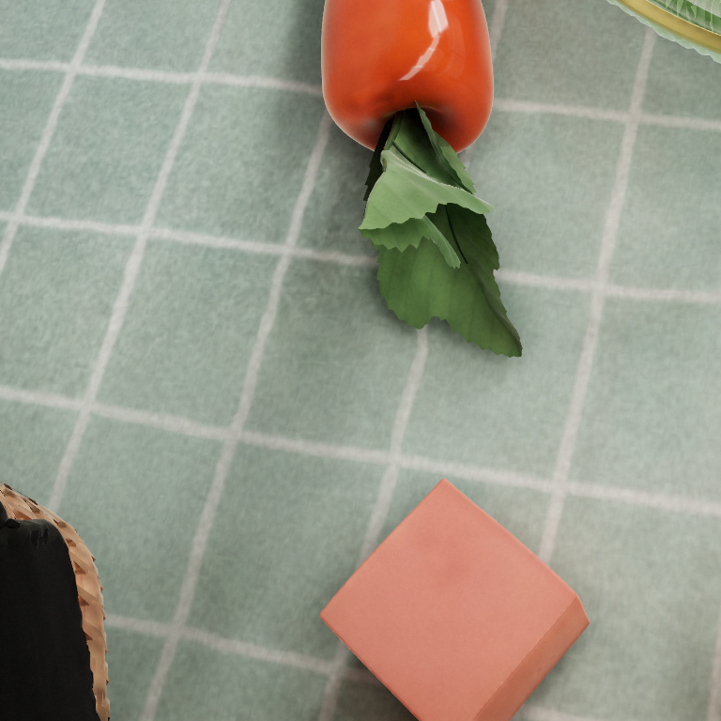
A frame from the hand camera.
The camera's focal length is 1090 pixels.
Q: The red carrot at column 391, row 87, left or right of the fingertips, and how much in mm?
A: left 17 mm
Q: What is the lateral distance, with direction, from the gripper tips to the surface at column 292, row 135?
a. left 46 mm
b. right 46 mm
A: a. left 46 mm
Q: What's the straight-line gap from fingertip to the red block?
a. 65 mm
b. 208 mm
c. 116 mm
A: c. 116 mm
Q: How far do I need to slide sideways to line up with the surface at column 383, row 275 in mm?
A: left 20 mm
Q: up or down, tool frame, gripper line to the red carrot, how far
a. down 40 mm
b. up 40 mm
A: b. up 40 mm
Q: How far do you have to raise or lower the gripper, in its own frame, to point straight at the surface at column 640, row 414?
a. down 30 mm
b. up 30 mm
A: a. down 30 mm
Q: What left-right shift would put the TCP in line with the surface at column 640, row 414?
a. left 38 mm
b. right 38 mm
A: b. right 38 mm
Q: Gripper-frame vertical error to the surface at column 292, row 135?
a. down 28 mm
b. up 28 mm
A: b. up 28 mm
